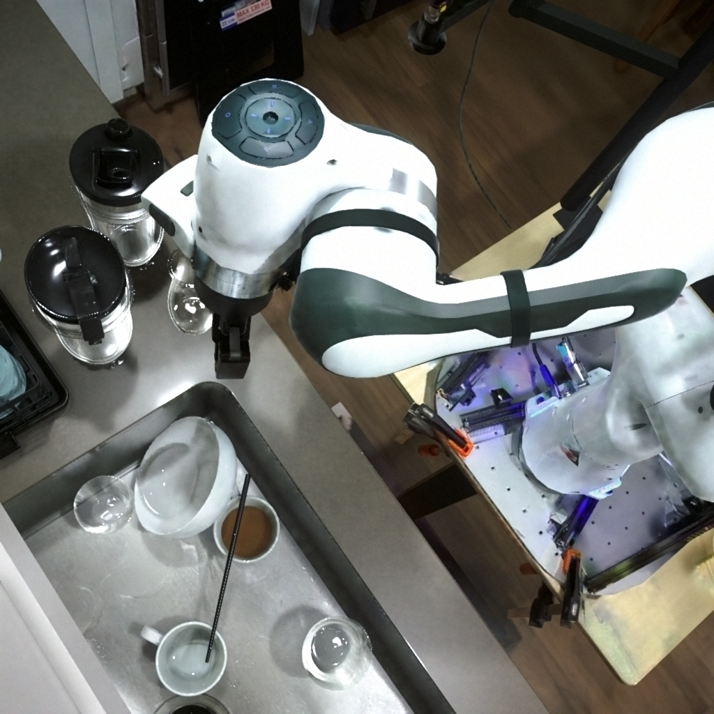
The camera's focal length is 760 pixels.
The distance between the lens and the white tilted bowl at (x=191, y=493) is 42 inches.
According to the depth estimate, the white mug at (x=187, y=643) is 38 inches from the camera.
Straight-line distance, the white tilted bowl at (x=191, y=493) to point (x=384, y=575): 12 inches.
